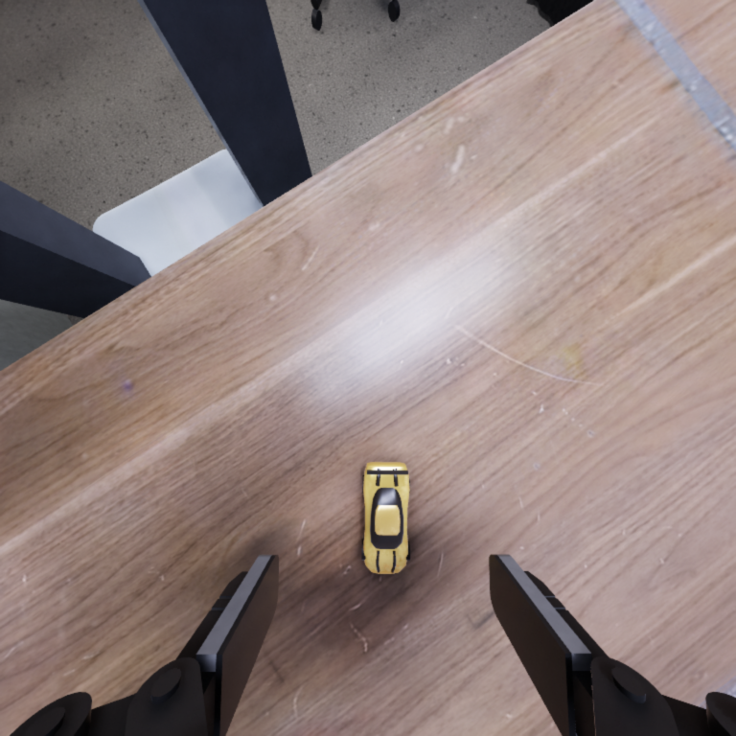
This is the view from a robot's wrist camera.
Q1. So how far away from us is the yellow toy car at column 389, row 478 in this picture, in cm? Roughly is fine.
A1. 15 cm

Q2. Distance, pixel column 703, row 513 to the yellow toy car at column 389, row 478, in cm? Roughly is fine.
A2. 22 cm

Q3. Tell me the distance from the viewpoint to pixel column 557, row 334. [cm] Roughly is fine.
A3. 17 cm

